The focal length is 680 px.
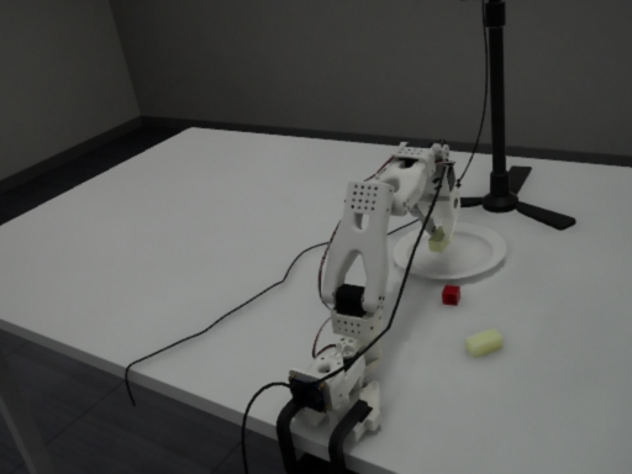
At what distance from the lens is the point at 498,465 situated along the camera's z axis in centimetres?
68.1

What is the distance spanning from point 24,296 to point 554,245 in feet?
2.803

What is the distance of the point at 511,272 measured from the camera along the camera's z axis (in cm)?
98.2

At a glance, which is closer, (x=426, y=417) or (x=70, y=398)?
(x=426, y=417)

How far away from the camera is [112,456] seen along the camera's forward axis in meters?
1.803

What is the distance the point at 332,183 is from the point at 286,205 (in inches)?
4.57

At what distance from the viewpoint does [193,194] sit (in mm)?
1413

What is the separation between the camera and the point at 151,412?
1.932m

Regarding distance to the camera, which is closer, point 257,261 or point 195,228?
point 257,261

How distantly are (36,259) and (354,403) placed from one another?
755 mm

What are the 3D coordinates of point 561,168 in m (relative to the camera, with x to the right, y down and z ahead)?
(0.451, -0.126, 1.259)

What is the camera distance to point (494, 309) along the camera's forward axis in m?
0.910

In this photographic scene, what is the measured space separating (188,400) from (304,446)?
0.181 metres

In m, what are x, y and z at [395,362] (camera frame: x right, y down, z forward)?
(0.098, 0.155, 0.844)

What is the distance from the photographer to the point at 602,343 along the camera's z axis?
817 millimetres

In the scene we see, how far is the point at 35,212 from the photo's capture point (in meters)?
1.454

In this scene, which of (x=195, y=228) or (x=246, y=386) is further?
(x=195, y=228)

